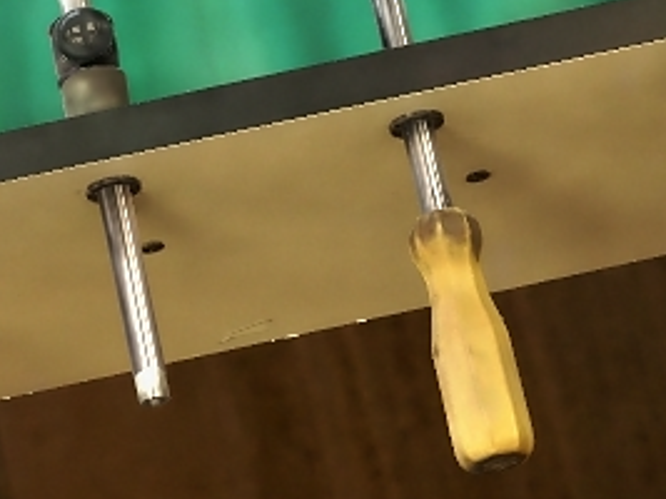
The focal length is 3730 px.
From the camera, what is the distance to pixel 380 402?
2.617 metres

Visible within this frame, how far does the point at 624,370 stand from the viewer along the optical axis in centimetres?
261.4

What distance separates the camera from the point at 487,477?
2.592m

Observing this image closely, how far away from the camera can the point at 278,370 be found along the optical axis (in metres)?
2.630

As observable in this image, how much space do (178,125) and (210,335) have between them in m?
0.265

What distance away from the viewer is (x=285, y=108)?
1.766 metres

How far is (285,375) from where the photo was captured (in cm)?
262.8

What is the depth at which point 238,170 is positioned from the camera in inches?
71.17

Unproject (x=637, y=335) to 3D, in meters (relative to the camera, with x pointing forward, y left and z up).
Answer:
(2.623, -0.214, -0.061)

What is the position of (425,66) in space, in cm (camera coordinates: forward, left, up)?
(177.0, -4.4, 8.7)

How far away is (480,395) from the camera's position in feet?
5.662

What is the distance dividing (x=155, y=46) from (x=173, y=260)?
0.361ft

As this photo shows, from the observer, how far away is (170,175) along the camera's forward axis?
1.796m

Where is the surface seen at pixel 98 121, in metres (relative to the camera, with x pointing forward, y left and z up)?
(1.770, 0.111, 0.061)

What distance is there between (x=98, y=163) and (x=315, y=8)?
192 mm
